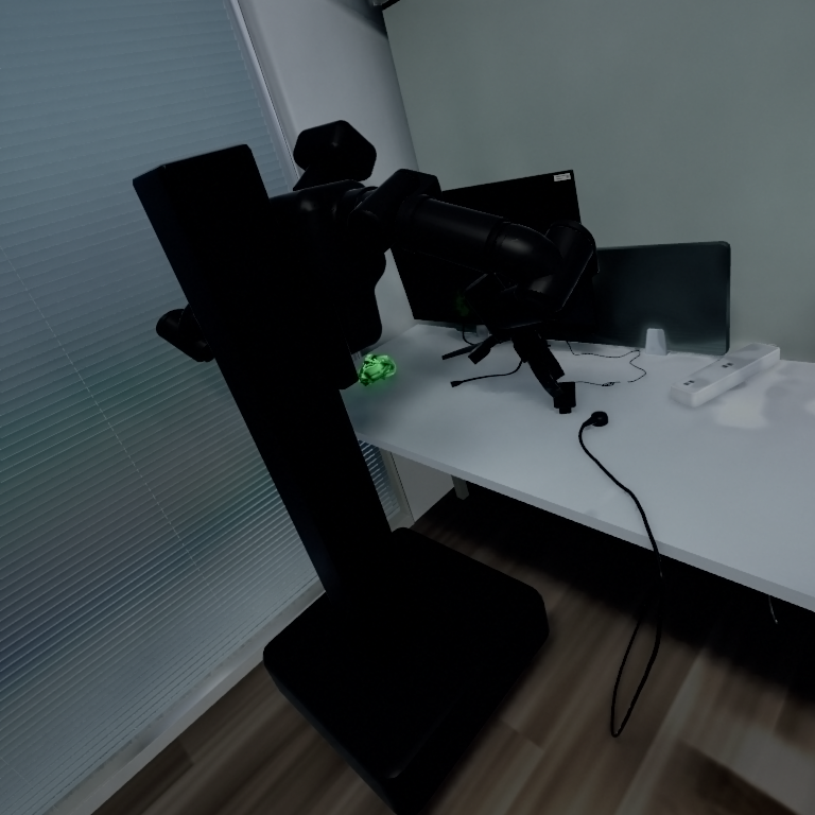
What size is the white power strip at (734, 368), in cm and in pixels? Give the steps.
Physical size ~ 25.4 cm
Edges: (673, 400), (778, 347)
Size in the image = sqrt((778 - 673)**2 + (400 - 347)**2) = 118 px
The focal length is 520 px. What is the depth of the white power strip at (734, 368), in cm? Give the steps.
Depth = focal length * physical size / size in the image = 520 * 25.4 / 118 = 111.9 cm
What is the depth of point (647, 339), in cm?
127.4
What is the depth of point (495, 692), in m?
1.27
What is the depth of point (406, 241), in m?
0.84
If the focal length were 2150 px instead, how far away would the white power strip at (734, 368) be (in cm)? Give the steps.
Depth = focal length * physical size / size in the image = 2150 * 25.4 / 118 = 462.8 cm
